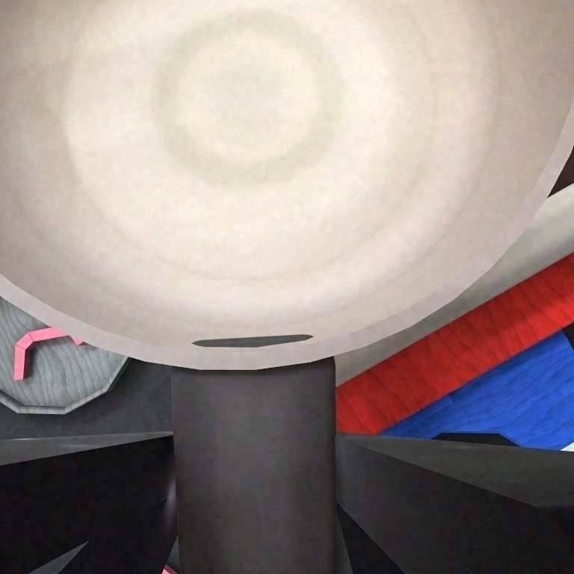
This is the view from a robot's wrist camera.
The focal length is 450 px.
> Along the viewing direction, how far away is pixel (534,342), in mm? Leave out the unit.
167
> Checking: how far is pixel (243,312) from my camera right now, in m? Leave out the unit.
0.090
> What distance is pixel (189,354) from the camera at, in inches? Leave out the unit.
2.6
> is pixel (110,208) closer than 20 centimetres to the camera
yes
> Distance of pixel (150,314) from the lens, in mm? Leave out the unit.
85
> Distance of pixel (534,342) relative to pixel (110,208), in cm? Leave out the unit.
15.2
